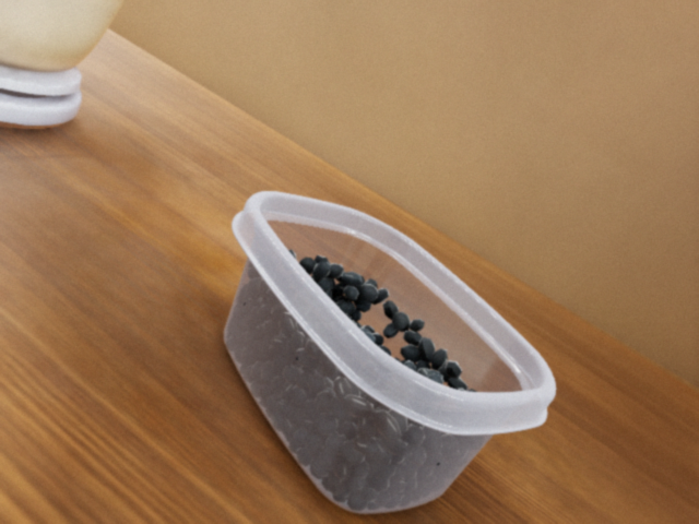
Query: Depth estimate for the clear plastic container @ (350, 437), please. Reply in plain English.
Result: 255 mm, roughly.
Query: Is point (570, 264) at less than 400 mm from the camera? True or false?
Result: false
Query: Range to point (252, 0)? Reply in plain English.
Result: It's 779 mm away.
Query: how far away is point (96, 176) from the camera in this shot
Reply in plain English.
Result: It's about 447 mm away.
Query: Next, the distance between point (570, 264) and point (4, 131). Reply in plain English.
Result: I get 526 mm.
Query: Which one is deeper in the image, point (192, 247) or point (86, 266)? Reply in plain English.
Result: It's point (192, 247).
Query: the camera and point (606, 124) more than 2000 mm apart? True or false?
Result: false
Query: Checking: how far is point (4, 131) from my camera right now? Reply in plain English.
Result: Depth: 443 mm.
